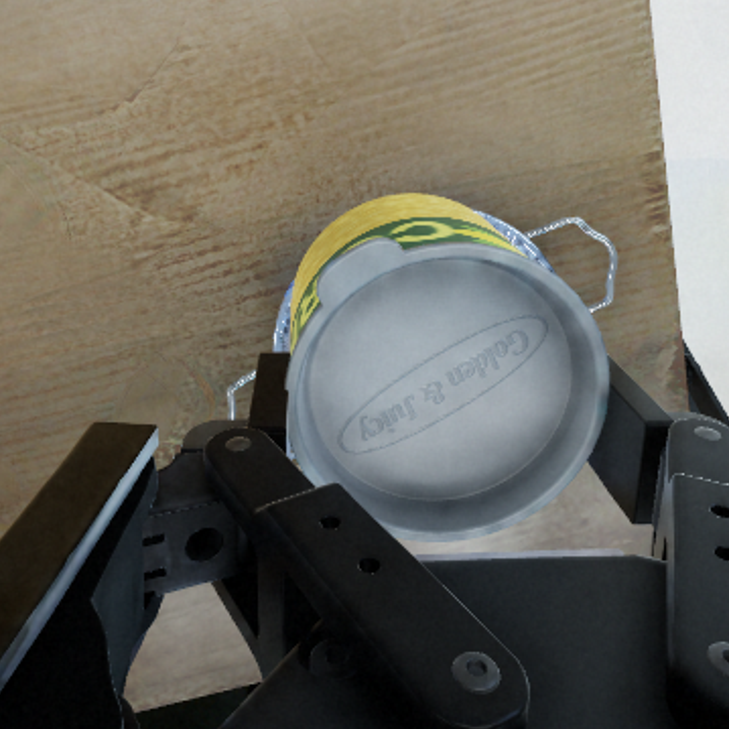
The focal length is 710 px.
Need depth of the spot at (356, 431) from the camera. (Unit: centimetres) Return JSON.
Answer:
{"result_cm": 15.5}
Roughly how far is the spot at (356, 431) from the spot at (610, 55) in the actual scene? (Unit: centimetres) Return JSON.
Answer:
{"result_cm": 16.6}
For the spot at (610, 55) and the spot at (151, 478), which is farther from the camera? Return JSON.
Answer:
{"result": "spot at (610, 55)"}
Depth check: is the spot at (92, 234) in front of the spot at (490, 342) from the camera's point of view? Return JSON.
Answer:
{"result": false}
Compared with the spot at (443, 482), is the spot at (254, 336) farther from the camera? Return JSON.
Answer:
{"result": true}
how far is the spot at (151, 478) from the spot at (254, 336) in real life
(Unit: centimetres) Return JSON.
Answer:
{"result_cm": 15.6}
